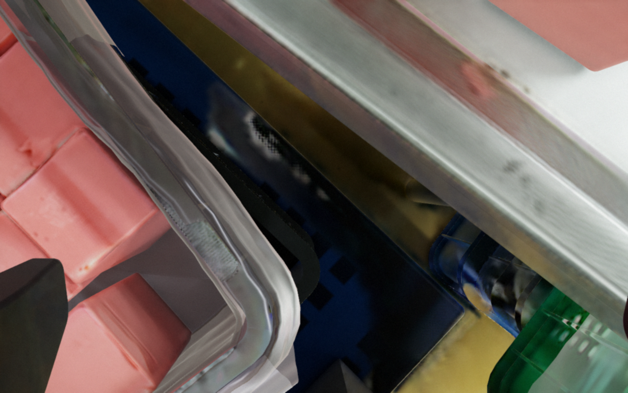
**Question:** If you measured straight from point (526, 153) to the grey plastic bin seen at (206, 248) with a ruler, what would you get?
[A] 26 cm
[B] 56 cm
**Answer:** [A] 26 cm

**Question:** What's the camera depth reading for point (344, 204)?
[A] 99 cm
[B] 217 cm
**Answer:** [A] 99 cm

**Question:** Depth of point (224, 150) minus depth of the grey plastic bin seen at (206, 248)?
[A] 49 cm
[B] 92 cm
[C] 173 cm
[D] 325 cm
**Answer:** [A] 49 cm

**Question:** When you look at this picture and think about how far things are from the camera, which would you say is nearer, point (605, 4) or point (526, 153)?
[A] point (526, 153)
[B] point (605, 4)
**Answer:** [B] point (605, 4)

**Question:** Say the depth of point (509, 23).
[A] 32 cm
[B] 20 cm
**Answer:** [A] 32 cm

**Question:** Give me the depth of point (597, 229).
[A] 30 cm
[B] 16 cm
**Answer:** [A] 30 cm

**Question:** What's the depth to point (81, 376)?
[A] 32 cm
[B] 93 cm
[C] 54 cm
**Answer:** [C] 54 cm

